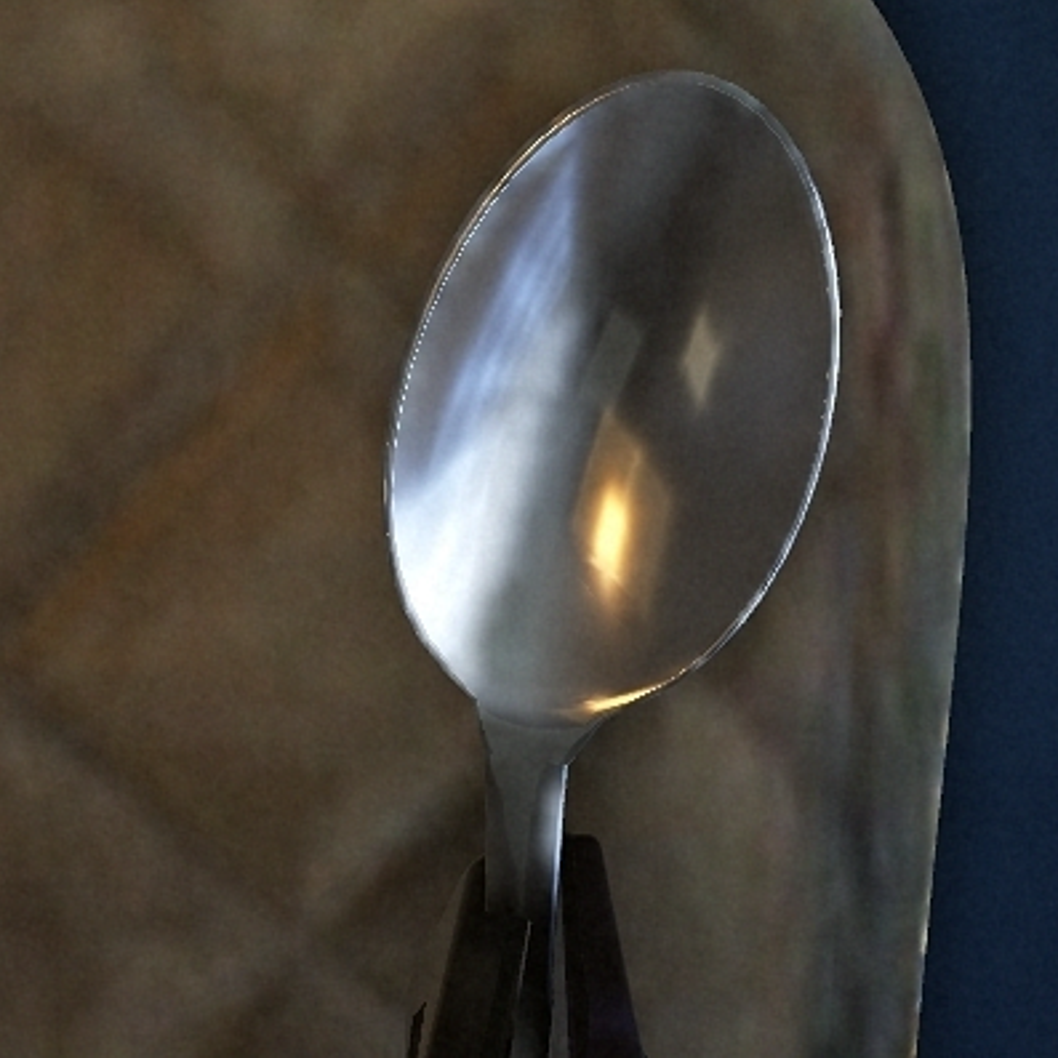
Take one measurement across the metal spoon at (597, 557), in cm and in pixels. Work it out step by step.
Real span: about 3.3 cm
Opposite edges: (381, 455), (740, 626)
Span in the image = sqrt((740 - 381)^2 + (626 - 455)^2) = 398 px
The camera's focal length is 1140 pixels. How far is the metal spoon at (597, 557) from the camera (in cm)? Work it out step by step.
Distance = focal length * real span / span in the image = 1140 * 3.3 / 398 = 9.5 cm
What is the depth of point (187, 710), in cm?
12.3
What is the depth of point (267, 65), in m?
0.102
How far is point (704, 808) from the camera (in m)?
0.127
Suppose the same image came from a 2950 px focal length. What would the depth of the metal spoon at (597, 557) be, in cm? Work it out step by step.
Distance = focal length * real span / span in the image = 2950 * 3.3 / 398 = 24.5 cm
